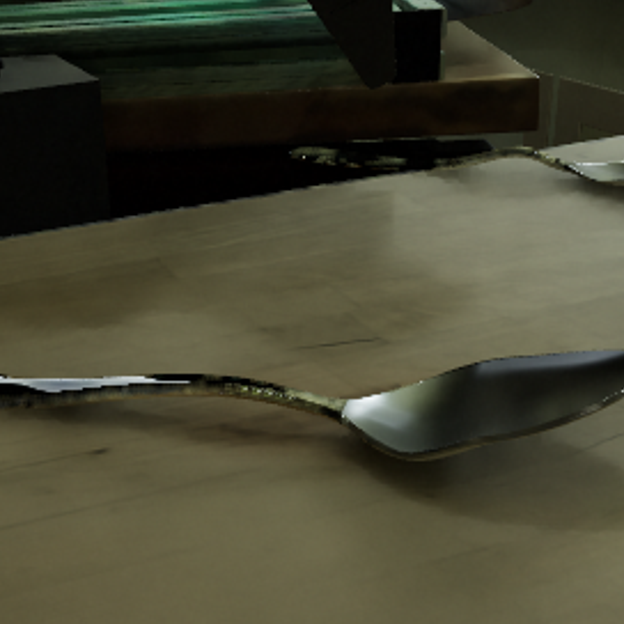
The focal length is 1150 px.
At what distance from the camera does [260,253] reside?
1.253ft

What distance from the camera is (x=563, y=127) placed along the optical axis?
61.35 inches

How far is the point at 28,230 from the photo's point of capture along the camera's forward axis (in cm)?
56.2

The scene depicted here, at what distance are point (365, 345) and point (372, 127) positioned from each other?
35.7cm

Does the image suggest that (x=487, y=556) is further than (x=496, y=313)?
No

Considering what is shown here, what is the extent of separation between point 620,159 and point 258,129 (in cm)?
23.1

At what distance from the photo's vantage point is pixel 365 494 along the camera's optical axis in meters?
0.24

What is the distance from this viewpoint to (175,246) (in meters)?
0.39

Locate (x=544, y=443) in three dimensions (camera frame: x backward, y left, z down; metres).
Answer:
(-0.264, -0.051, 0.030)

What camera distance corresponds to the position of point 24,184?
55.3 cm

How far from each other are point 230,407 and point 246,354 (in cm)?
3.1

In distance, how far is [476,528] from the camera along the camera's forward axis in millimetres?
232

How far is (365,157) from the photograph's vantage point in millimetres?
479

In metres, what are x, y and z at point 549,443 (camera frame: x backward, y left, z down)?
(-0.264, -0.052, 0.030)

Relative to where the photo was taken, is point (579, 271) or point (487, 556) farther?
point (579, 271)

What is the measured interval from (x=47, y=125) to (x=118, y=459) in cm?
32.8
